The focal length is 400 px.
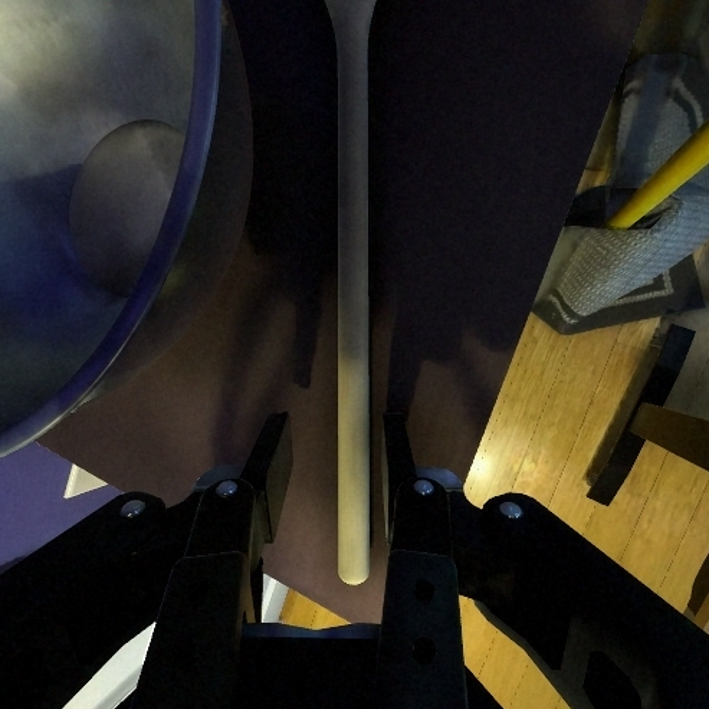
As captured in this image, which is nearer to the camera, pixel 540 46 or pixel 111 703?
pixel 540 46

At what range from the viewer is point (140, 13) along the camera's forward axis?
0.156 metres

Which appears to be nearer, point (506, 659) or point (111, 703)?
point (111, 703)

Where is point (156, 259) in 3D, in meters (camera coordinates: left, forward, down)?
(0.042, 0.085, -0.020)

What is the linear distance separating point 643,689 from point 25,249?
255 millimetres

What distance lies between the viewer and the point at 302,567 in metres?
0.157

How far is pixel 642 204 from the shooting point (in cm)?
103.6

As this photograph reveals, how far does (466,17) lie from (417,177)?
0.183ft

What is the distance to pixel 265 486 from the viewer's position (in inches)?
3.90

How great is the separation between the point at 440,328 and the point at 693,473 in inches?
66.68

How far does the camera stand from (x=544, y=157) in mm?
133

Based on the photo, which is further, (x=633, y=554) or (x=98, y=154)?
(x=633, y=554)

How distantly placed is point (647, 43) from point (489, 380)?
1898 mm

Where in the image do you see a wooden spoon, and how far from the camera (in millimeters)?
[353,435], 138 millimeters

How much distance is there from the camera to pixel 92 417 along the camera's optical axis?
7.44 inches

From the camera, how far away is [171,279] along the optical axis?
0.097 m

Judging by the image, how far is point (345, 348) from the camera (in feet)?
0.458

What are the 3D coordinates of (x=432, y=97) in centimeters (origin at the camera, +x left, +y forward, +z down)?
(-2.8, 14.4, -9.1)
